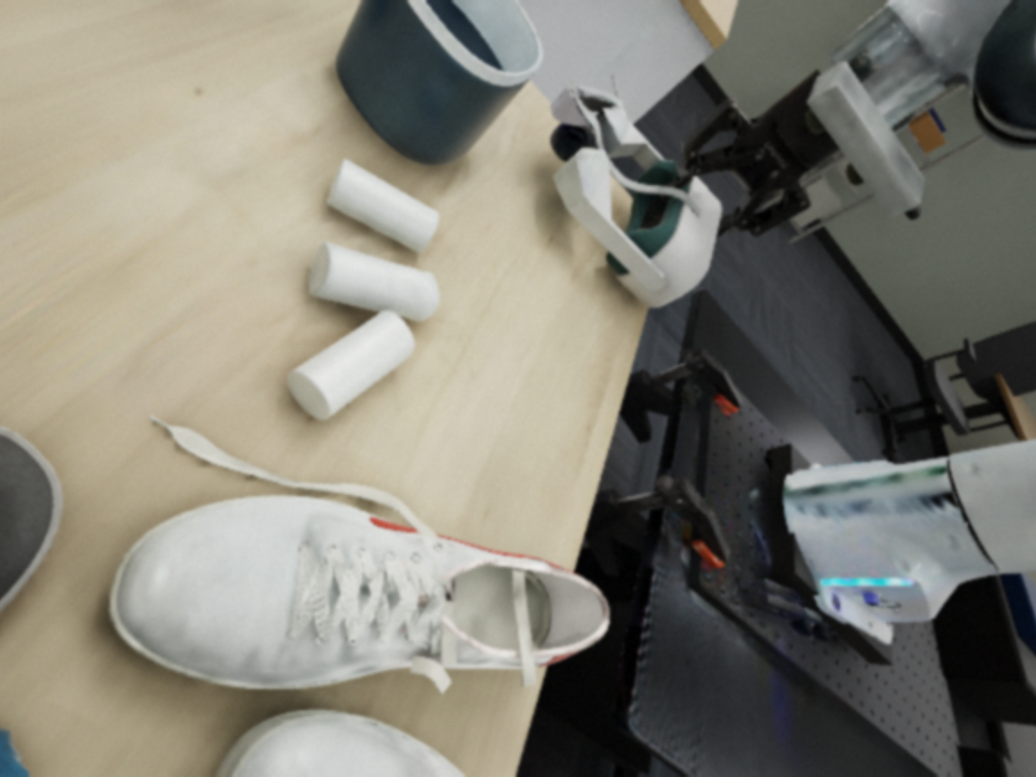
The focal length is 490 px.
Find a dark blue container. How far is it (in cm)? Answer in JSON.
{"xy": [452, 67], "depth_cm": 35.5}
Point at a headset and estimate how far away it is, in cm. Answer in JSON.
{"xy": [660, 270], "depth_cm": 51.3}
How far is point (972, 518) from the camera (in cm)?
43.3
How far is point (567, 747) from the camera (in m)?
1.298
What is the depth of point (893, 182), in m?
0.407
